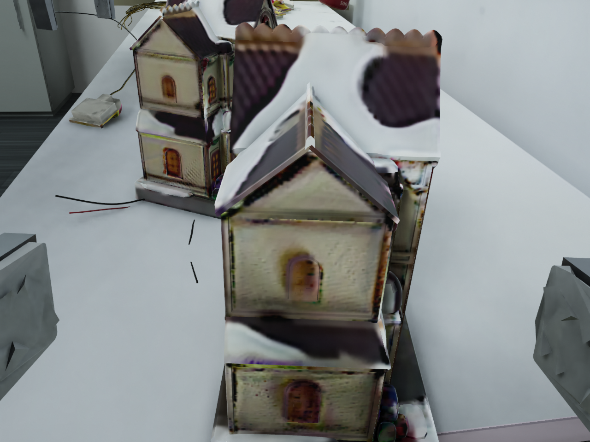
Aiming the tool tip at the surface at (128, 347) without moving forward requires 7.3 cm left and 8.3 cm down.
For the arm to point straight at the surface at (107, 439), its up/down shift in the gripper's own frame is 9.3 cm down.
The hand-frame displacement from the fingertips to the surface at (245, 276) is 1.5 cm left, 2.3 cm down and 6.0 cm forward.
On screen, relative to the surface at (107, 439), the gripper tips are higher.
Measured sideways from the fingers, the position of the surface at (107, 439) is 6.7 cm left.
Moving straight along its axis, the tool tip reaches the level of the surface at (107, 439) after 7.6 cm.
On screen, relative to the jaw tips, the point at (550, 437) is lower.
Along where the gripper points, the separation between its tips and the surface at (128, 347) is 11.8 cm.
